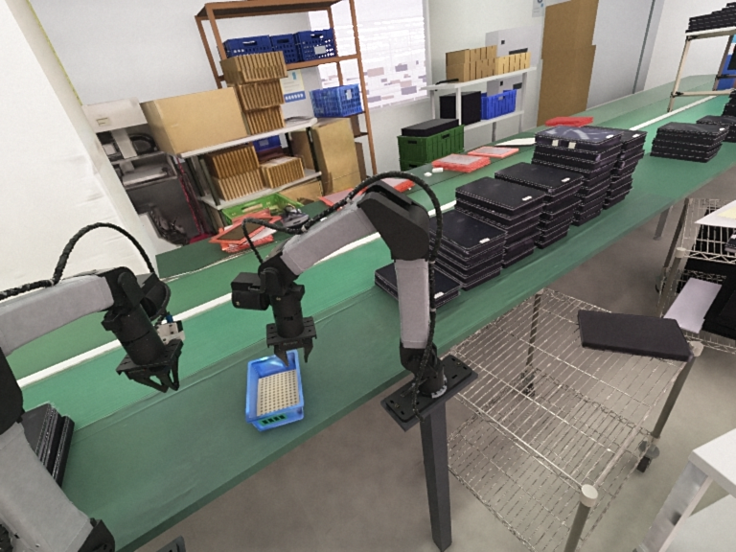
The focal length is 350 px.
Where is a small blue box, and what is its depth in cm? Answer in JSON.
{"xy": [261, 366], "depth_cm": 85.5}
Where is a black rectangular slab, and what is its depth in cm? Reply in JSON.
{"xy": [632, 330], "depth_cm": 100.5}
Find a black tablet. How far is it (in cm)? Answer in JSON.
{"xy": [459, 235], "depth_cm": 104.8}
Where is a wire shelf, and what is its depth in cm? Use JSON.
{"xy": [590, 497], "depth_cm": 68.1}
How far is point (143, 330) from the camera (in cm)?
60.9
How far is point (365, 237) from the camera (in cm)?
150.2
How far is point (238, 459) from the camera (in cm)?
70.4
